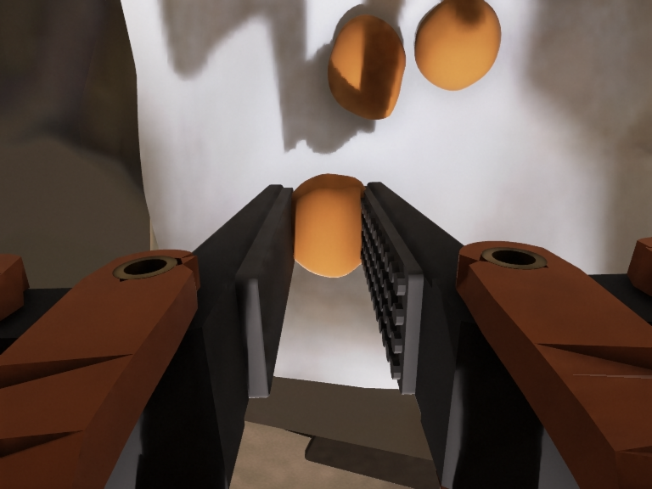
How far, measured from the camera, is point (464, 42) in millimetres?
113

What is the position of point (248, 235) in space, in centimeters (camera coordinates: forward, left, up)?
(6.1, 1.3, 0.2)

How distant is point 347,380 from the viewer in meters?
0.13

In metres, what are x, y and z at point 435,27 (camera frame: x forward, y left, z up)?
(0.115, -0.035, 0.070)

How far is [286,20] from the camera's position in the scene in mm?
118

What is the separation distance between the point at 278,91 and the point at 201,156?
3.8 cm

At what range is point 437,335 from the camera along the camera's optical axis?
0.136 ft

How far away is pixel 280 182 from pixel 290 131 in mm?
20

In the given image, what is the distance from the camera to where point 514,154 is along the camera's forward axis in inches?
5.09

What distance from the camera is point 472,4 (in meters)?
0.11

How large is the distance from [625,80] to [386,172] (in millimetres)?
77

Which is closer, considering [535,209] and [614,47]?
[614,47]

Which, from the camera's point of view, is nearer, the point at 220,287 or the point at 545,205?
the point at 220,287

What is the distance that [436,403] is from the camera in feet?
0.14

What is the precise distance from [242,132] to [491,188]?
93 millimetres

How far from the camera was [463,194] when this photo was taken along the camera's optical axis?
0.14m

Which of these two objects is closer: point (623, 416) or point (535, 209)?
point (623, 416)

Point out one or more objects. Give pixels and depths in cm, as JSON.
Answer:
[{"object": "orange ball", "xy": [328, 195], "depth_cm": 9.2}]
